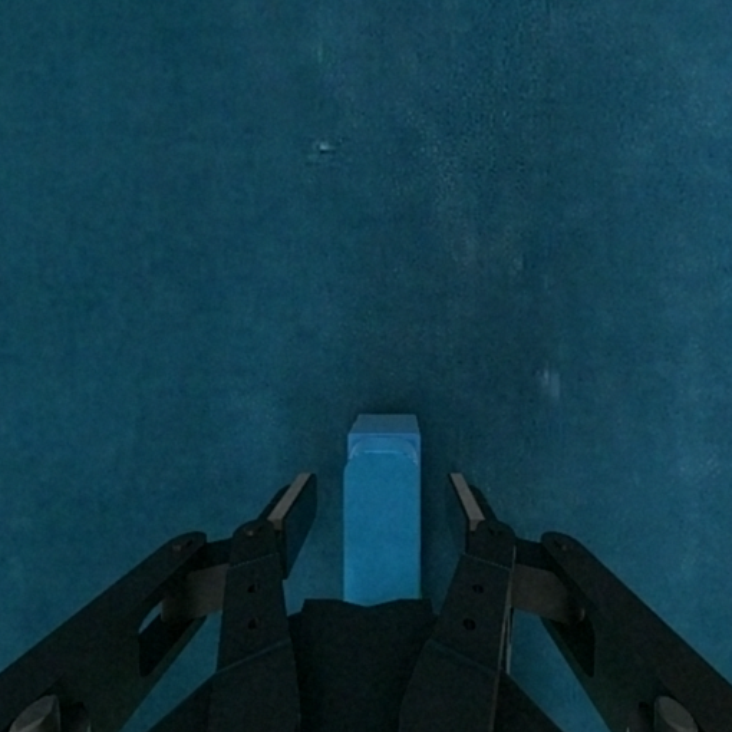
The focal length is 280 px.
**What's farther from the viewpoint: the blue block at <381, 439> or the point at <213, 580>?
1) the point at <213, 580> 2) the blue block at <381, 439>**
2) the blue block at <381, 439>

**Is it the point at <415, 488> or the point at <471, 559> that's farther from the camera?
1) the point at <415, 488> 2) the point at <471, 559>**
1) the point at <415, 488>

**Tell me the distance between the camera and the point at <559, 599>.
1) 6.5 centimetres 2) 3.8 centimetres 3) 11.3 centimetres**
1) 6.5 centimetres

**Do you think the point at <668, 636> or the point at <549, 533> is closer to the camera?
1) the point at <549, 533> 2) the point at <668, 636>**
2) the point at <668, 636>

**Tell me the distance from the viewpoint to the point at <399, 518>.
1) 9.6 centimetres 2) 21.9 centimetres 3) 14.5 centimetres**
1) 9.6 centimetres

